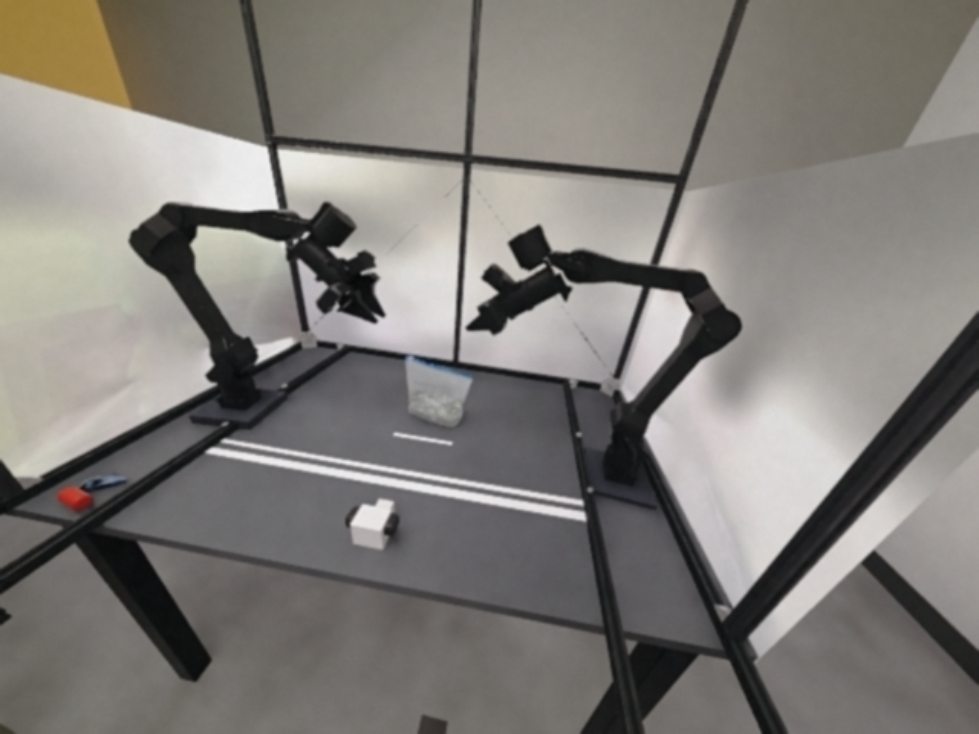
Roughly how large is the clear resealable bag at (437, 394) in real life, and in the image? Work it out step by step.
Physical span ~ 15.9 cm
Opposite edges: (408, 385), (463, 402)
Apparent span = sqrt((463 - 408)**2 + (402 - 385)**2) = 58 px
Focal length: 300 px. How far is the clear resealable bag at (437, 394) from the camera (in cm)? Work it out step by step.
Depth = focal length * physical span / apparent span = 300 * 15.9 / 58 = 82.2 cm
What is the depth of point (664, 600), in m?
0.480
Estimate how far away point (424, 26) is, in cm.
154.4
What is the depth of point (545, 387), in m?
1.063
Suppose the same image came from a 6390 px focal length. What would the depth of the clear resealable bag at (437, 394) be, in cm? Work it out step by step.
Depth = focal length * physical span / apparent span = 6390 * 15.9 / 58 = 1751.7 cm
